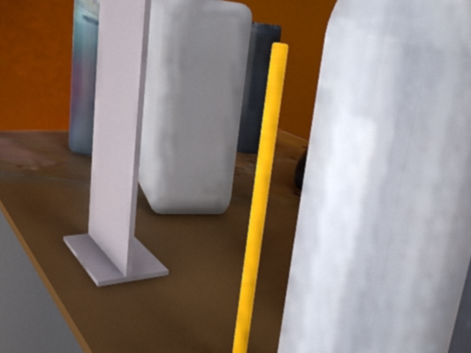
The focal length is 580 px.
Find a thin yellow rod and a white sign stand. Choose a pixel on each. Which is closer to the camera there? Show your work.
Thin yellow rod: pixel (242, 330), depth: about 24.3 cm
White sign stand: pixel (125, 67), depth: about 29.6 cm
Compare the depths: 24.3 < 29.6
Closer: thin yellow rod
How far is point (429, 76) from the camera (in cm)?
13.1
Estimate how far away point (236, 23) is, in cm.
38.7
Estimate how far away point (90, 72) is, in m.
0.51
